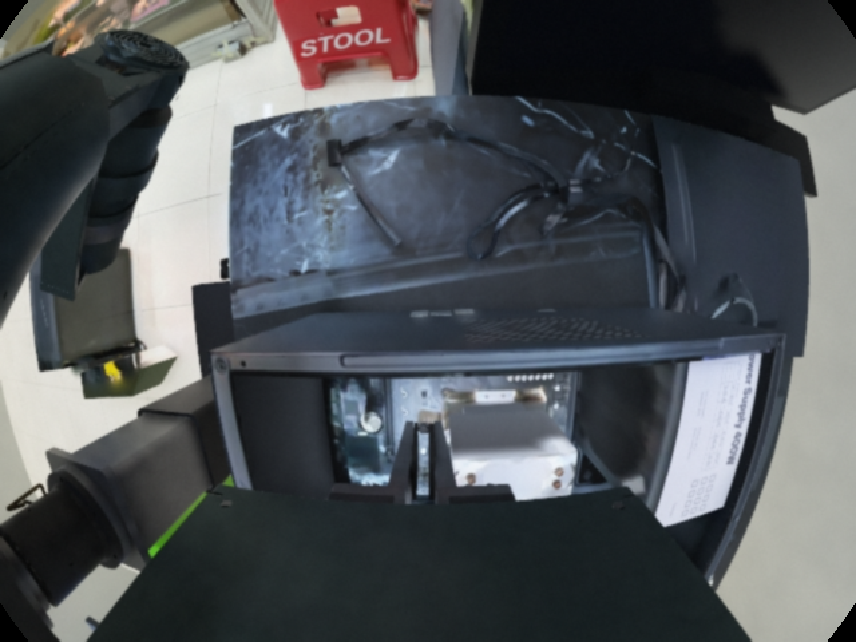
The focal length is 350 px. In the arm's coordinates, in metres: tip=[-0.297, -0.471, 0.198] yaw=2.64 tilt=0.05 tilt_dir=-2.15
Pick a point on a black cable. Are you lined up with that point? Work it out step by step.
Black cable: at (654, 230)
Where the gripper would land: (425, 372)
Gap right in the image ≈ 0.250 m
Gap up in the image ≈ 0.149 m
Image right, in the arm's axes = (cos(yaw), sin(yaw)) = (cos(2.64), sin(2.64)) = (-0.877, 0.481)
Image up, in the arm's axes = (-sin(yaw), cos(yaw)) = (-0.481, -0.877)
Move = gap right × image right + gap up × image up = 0.250 × (-0.877, 0.481) + 0.149 × (-0.481, -0.877) = (-0.291, -0.010) m
New position = tip + move = (-0.297, -0.471) + (-0.291, -0.010) = (-0.588, -0.481) m
Distance to move = √((-0.291)² + (-0.010)²) = 0.291 m
Lined up (within 0.02 m)? 0.291 ≥ 0.02, so no
